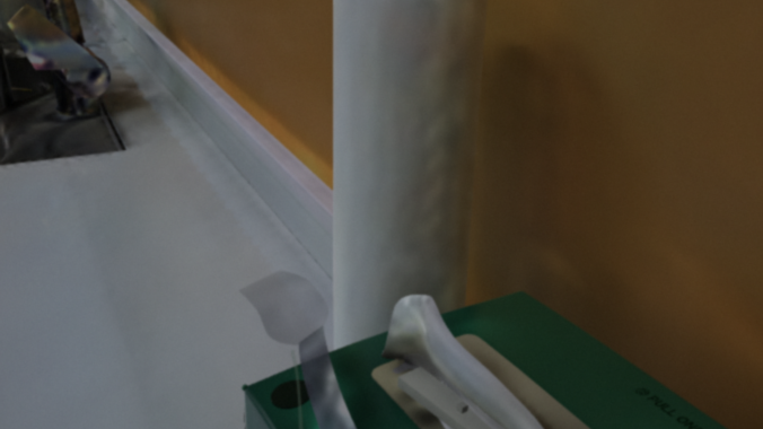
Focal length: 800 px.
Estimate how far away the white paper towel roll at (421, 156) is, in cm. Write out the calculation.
Real span ≈ 5.5 cm
Edges: (333, 156), (475, 156)
Span in pixels = 475 - 333 = 142 px
Distance from the camera = focal length × real span / span in pixels = 800 × 5.5 / 142 = 31.0 cm
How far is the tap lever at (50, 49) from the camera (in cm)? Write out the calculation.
Real span ≈ 4.4 cm
Edges: (35, 69), (64, 32)
Span in pixels = √((64 - 35)² + (69 - 32)²) = 47 px
Distance from the camera = focal length × real span / span in pixels = 800 × 4.4 / 47 = 74.9 cm
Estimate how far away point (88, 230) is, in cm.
57.9
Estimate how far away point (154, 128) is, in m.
0.80
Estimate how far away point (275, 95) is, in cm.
66.1
